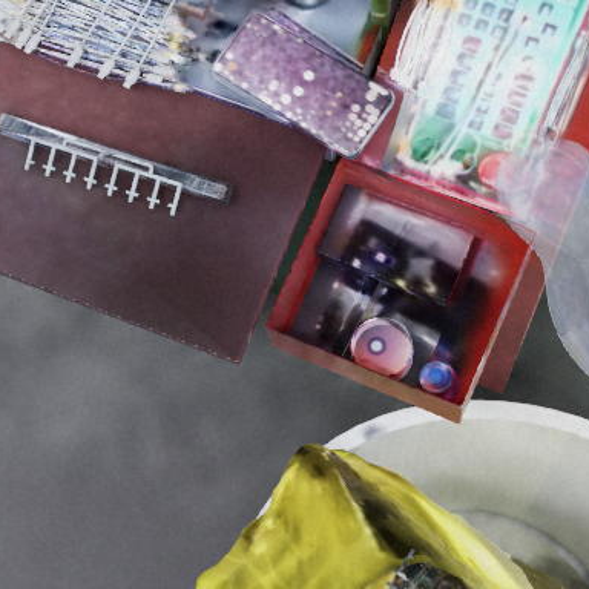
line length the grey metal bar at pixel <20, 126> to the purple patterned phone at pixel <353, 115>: 1.0 ft
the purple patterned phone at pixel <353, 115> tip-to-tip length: 0.5 ft
